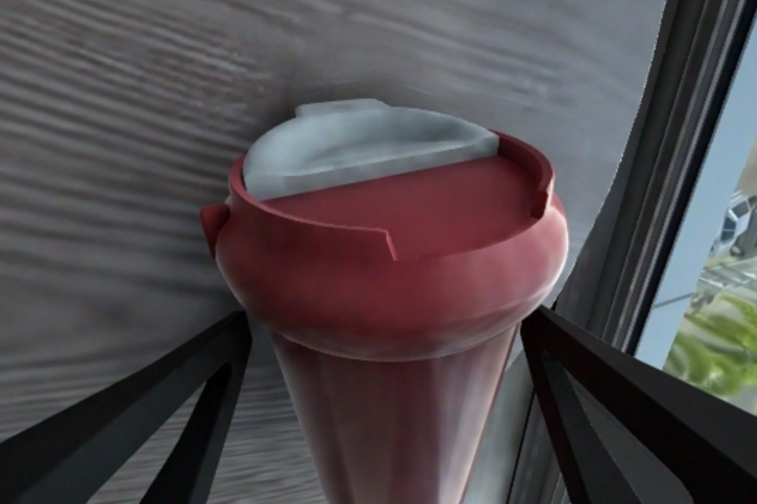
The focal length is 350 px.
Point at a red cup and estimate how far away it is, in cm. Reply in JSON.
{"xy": [422, 313], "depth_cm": 5.5}
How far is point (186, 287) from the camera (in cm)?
12.6
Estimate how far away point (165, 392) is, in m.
0.072
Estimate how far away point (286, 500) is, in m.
0.183
